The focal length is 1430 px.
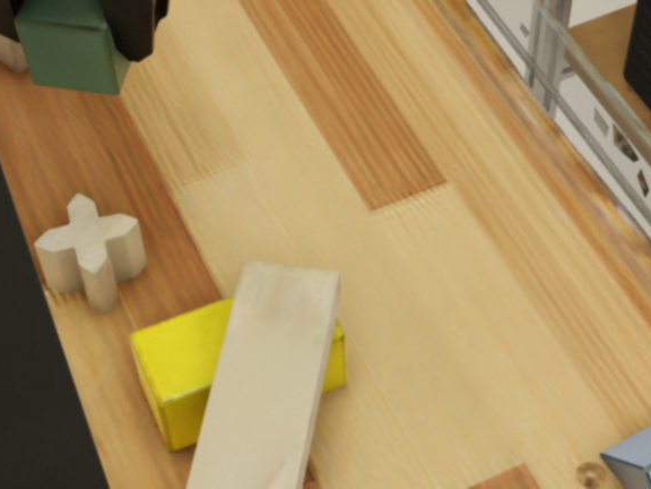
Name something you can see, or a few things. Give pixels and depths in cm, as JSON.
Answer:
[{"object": "plain wooden plank", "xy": [267, 328], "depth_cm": 41.7}, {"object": "beige block", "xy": [118, 240], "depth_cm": 46.5}]

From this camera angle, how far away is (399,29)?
54.9cm

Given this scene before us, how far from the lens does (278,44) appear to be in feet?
1.793

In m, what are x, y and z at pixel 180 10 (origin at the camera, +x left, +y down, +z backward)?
(0.057, -0.091, -0.559)

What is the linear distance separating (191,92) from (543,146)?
0.131m

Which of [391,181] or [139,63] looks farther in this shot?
[139,63]

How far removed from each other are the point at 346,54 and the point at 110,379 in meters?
0.161

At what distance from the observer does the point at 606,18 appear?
1.063m

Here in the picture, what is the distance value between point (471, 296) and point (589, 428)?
60 millimetres

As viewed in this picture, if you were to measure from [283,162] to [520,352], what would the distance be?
0.369 ft

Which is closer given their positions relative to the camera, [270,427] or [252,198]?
[270,427]

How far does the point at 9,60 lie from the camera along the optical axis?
538mm

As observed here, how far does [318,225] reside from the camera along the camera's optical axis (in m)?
0.494

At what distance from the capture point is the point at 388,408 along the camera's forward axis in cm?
45.0

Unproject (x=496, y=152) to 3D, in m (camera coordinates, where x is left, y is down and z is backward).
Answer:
(-0.061, -0.033, -0.511)

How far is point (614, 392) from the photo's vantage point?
451mm

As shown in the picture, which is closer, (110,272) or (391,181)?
(110,272)

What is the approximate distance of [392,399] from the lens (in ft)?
1.483
